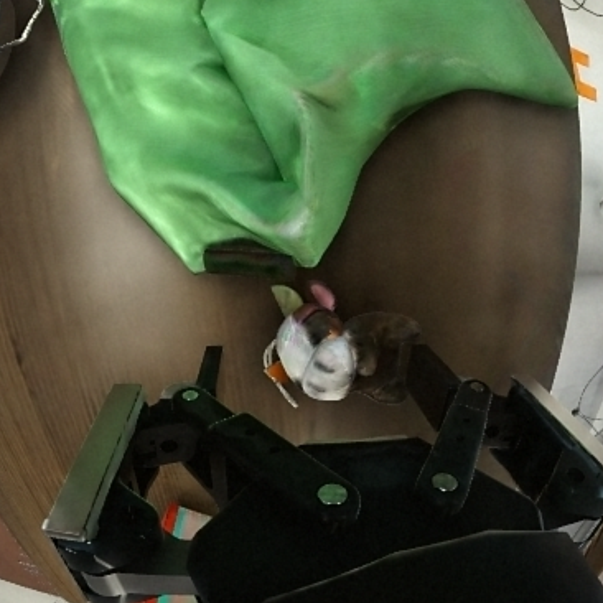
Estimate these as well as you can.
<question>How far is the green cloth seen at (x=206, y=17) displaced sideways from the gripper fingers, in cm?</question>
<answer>left by 4.8 cm</answer>
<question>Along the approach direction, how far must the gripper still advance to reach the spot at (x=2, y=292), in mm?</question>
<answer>approx. 24 mm</answer>
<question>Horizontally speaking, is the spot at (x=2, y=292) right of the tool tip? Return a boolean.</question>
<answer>false</answer>
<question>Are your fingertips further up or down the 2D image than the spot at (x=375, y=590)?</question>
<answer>up</answer>
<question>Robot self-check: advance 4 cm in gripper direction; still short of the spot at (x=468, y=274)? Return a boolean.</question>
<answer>false</answer>
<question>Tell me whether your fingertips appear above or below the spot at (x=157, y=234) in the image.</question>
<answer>below</answer>
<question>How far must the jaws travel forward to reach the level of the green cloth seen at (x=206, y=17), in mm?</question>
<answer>approx. 6 mm</answer>
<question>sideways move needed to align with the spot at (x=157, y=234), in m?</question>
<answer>left by 0.072 m</answer>
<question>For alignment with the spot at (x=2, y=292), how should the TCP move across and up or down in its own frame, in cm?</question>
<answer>left by 17.1 cm, then up by 2.6 cm</answer>
